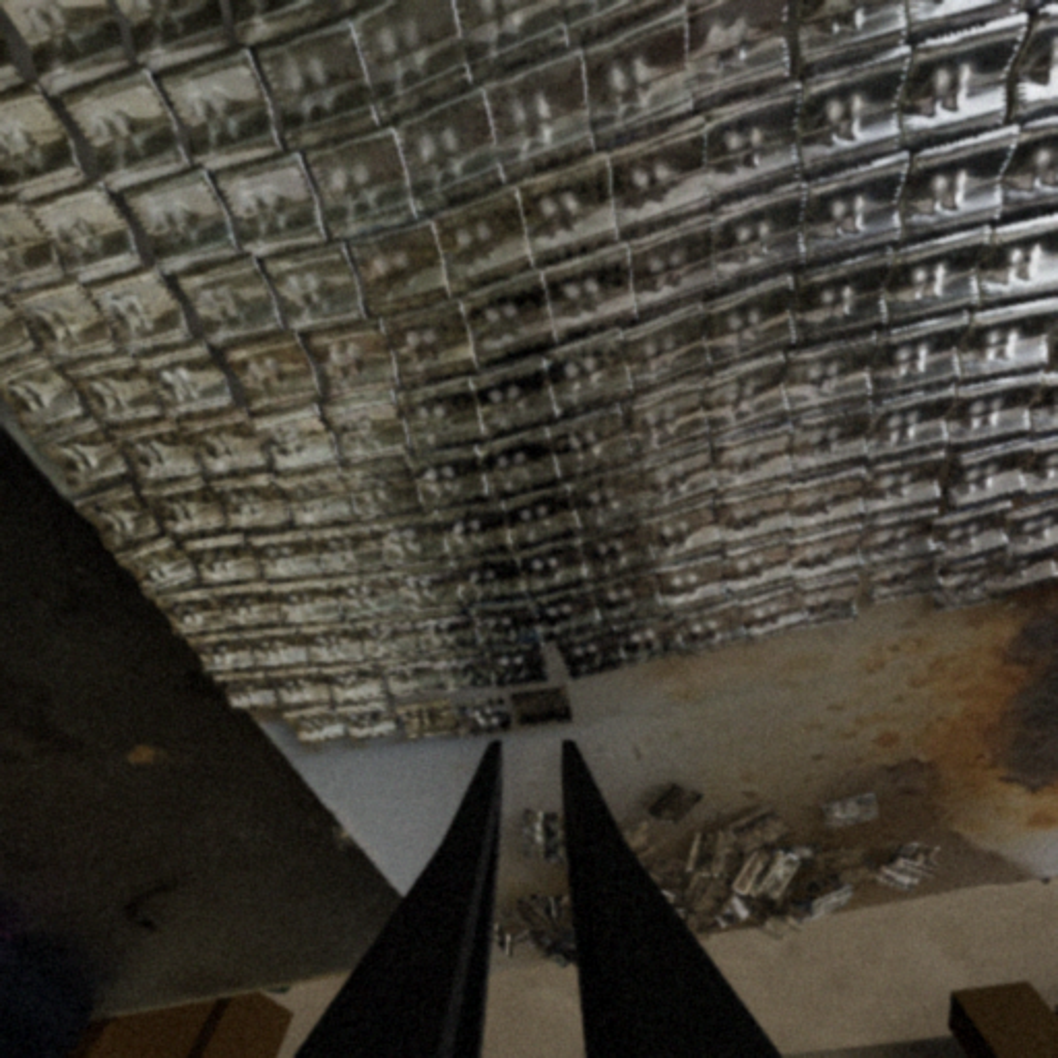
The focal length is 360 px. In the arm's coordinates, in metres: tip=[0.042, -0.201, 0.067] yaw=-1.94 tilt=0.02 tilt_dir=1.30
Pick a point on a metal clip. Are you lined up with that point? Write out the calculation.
Metal clip: at (852, 226)
Spot straight below the gripper: (532, 714)
Offset right in the picture ~ 0.061 m
Offset up in the picture ~ 0.127 m
Picture right, in the arm's axes = (cos(yaw), sin(yaw)) = (cos(-1.94), sin(-1.94)) = (-0.361, -0.933)
Picture up, in the arm's axes = (-sin(yaw), cos(yaw)) = (0.933, -0.361)
Move = offset right * picture right + offset up * picture up = 0.061 * (-0.361, -0.933) + 0.127 * (0.933, -0.361) = (0.096, -0.103) m
Goal = tip + move = (0.042, -0.201) + (0.096, -0.103) = (0.138, -0.304) m
Length of the move = sqrt(0.096**2 + (-0.103)**2) = 0.141 m
Lined up (within 0.02 m)? 0.141 >= 0.02, so no
